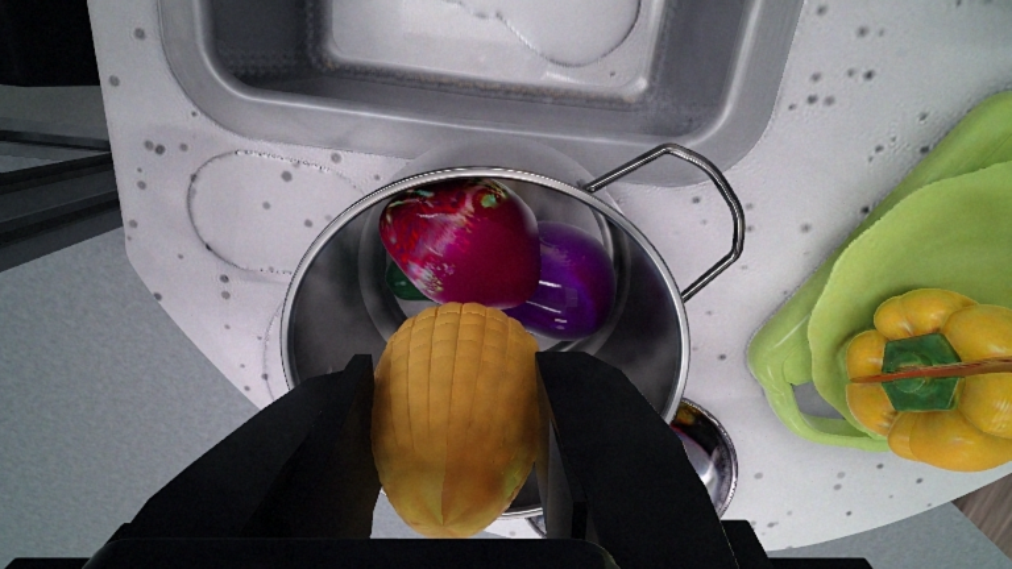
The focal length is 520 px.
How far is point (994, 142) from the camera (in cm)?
15.2
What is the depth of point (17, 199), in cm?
28.1
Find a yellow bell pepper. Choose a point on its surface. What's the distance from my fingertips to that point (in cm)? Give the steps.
Where the fingertips would meet: at (459, 409), depth ≈ 9.8 cm
Yellow bell pepper: at (949, 420), depth ≈ 13.7 cm
Ahead = object depth − fingertip depth = 13.7 − 9.8 = 3.9 cm
Right of the fingertips ≈ 12.6 cm
Down from the fingertips ≈ 1.2 cm
Straight-line distance = √(ahead² + right² + down²) = √(3.9² + 12.6² + 1.2²) = 13.2 cm
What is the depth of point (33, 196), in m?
0.290
